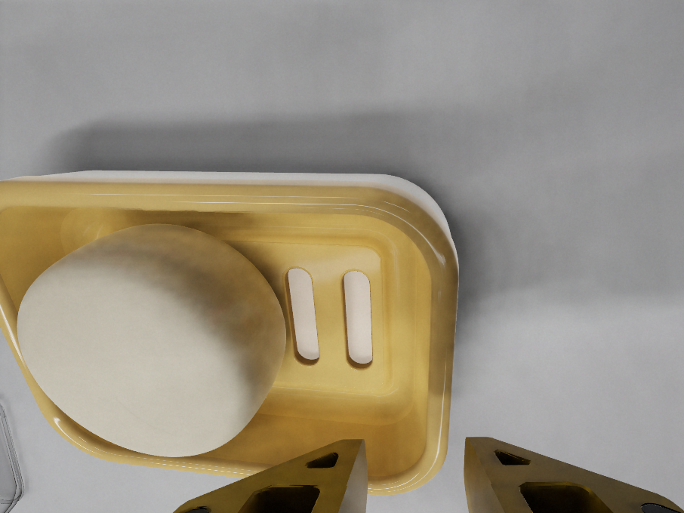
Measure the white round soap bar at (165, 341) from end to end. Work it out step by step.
Actual size ≈ 6.0 cm
Opposite edges: (50, 265), (260, 405)
Apparent size = √((260 - 50)² + (405 - 265)²) = 252 px
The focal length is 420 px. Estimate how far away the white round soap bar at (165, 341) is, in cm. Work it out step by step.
Distance from the camera = focal length · actual size / apparent size = 420 · 6.0 / 252 = 10.0 cm
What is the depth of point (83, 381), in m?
0.107
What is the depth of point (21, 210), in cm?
11.0
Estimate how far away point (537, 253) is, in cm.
12.0
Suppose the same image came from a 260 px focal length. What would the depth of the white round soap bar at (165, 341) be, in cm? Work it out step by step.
Distance from the camera = focal length · actual size / apparent size = 260 · 6.0 / 252 = 6.2 cm
